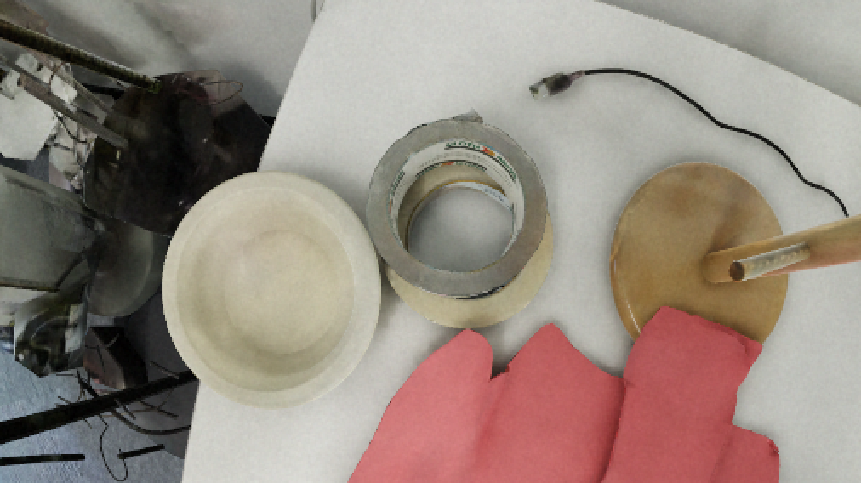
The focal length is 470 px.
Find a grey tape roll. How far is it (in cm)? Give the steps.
Pixel: (424, 152)
Edge pixels: (393, 144), (520, 272)
Size in pixels = √((520 − 393)² + (272 − 144)²) = 180 px
Real size ≈ 10.2 cm
Distance from the camera = focal length × real size ÷ size in pixels = 470 × 10.2 ÷ 180 = 26.6 cm
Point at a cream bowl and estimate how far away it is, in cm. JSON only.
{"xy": [302, 264], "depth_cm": 32.9}
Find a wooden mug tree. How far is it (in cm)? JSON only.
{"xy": [712, 245], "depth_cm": 31.3}
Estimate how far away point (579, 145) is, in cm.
34.6
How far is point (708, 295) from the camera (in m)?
0.305
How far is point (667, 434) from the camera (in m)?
0.284
